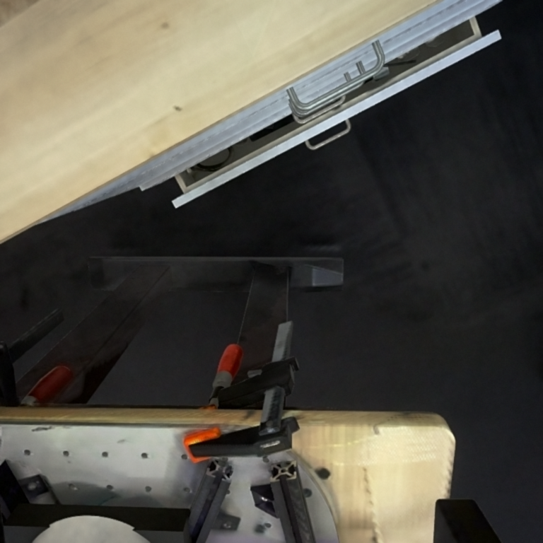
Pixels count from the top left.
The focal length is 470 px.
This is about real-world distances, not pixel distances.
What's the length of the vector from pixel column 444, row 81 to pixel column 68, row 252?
It comes to 1.14 m.
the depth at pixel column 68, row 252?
It's about 1.38 m away.
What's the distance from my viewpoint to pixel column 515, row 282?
I'd estimate 1.34 m.
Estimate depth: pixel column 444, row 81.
It's 1.19 m away.
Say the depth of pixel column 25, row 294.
Looks like 1.43 m.
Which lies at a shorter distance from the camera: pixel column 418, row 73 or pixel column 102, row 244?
Looks like pixel column 418, row 73.
